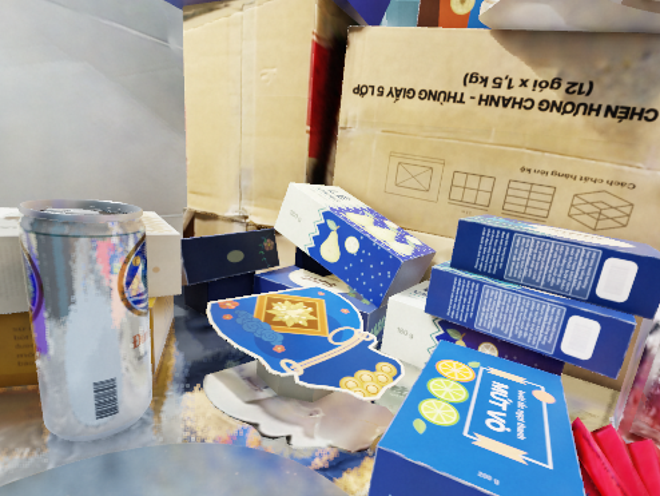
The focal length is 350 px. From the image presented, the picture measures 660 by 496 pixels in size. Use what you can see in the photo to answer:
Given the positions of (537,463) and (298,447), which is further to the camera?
(298,447)

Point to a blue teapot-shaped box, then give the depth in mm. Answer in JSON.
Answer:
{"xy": [309, 356], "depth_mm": 241}

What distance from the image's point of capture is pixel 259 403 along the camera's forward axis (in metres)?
0.265

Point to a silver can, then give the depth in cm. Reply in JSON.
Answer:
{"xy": [106, 257], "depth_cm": 20.8}

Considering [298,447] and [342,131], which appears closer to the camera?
[298,447]

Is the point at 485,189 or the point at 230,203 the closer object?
the point at 485,189

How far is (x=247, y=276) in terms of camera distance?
425mm

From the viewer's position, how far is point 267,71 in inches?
19.10

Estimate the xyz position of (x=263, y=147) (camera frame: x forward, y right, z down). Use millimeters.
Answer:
(505, -80, -132)

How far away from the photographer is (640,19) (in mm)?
269

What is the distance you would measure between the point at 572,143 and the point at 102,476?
439mm

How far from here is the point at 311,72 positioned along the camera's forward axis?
0.447 metres

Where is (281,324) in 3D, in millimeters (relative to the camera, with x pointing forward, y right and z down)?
(270, -32, 58)

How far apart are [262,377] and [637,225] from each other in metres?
0.373

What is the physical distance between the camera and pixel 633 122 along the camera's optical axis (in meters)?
0.291

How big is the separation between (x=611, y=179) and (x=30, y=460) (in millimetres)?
479

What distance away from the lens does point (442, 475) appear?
0.478ft

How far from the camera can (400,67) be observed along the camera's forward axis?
0.410m

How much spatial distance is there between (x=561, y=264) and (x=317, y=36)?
37.8 cm
